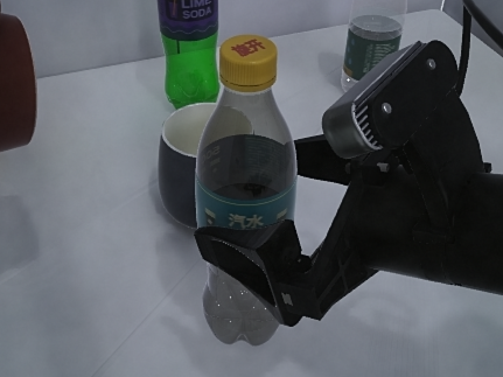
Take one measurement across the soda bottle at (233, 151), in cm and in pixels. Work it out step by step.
True size ~ 5.7 cm
Edges: (197, 151), (295, 151)
Size in pixels = 295 - 197 = 98 px
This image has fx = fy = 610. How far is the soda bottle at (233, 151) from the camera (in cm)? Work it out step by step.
Depth = focal length * true size / size in pixels = 610 * 5.7 / 98 = 35.5 cm
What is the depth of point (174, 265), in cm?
52.6
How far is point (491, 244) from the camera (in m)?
0.267
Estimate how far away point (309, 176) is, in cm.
41.3
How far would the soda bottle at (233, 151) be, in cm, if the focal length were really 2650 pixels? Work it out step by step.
Depth = focal length * true size / size in pixels = 2650 * 5.7 / 98 = 154.1 cm
